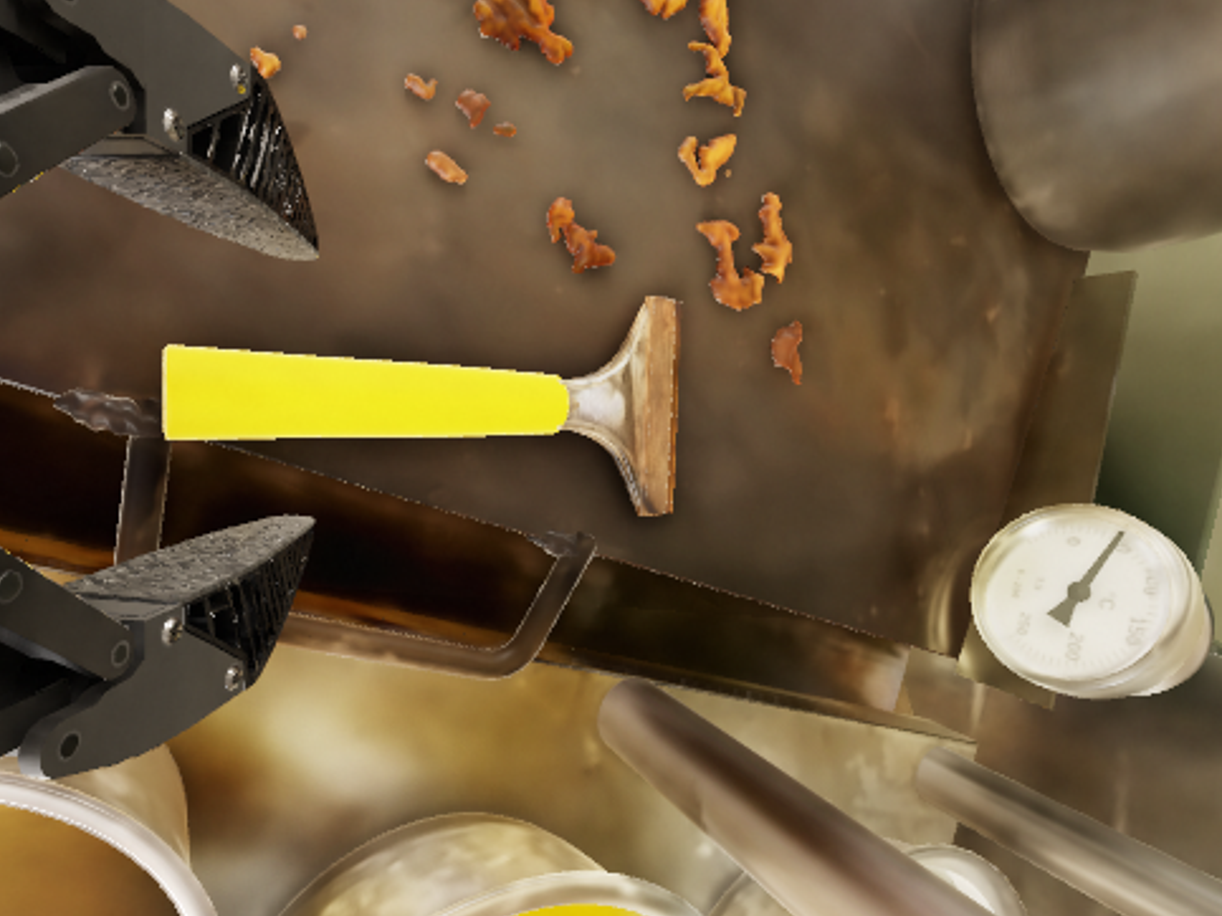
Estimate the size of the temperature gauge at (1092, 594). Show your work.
True size ≈ 9.0 cm
Edge pixels: (1092, 503), (1092, 698)
Size in the image = 698 - 503 = 195 px
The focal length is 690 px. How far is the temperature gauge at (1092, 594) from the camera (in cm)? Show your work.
Distance from the camera = focal length · true size / size in the image = 690 · 9.0 / 195 = 31.8 cm
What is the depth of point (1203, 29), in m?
0.31
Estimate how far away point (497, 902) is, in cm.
21.8
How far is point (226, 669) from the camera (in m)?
0.14
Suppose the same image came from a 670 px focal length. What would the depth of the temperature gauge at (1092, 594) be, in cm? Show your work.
Distance from the camera = focal length · true size / size in the image = 670 · 9.0 / 195 = 30.9 cm
